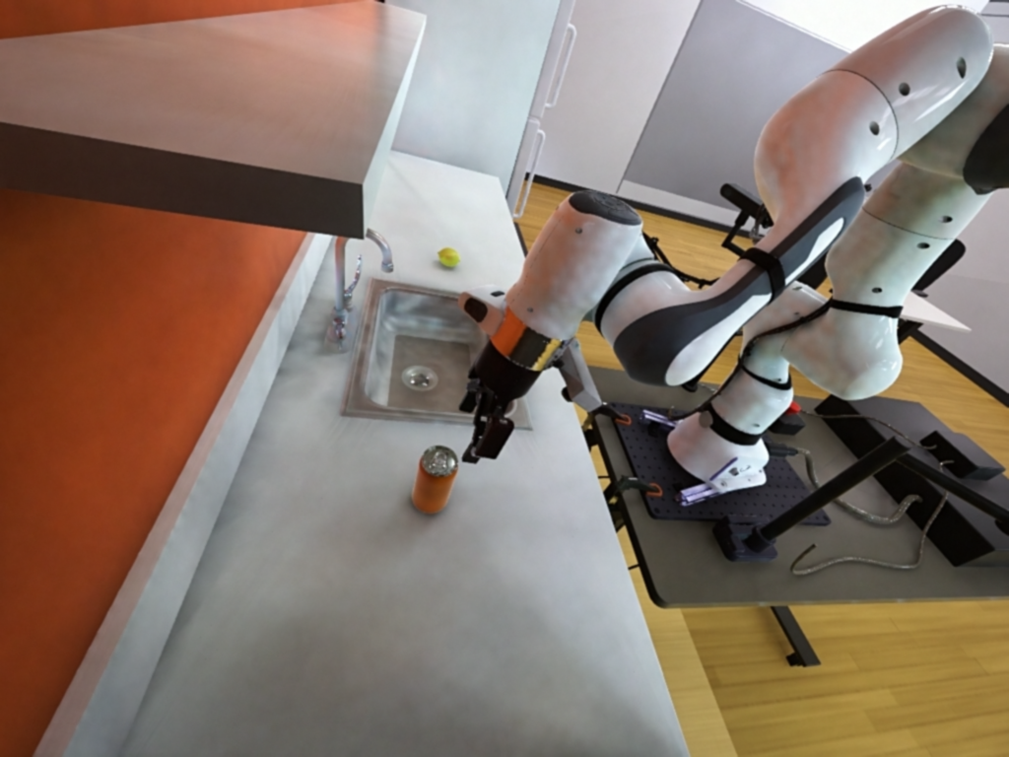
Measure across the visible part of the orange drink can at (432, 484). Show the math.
Real size ≈ 11.0 cm
Opposite edges: (426, 512), (443, 445)
Size in pixels = √((443 − 426)² + (512 − 445)²) = 69 px
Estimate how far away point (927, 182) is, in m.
0.474
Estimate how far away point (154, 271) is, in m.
0.373
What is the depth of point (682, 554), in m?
0.738
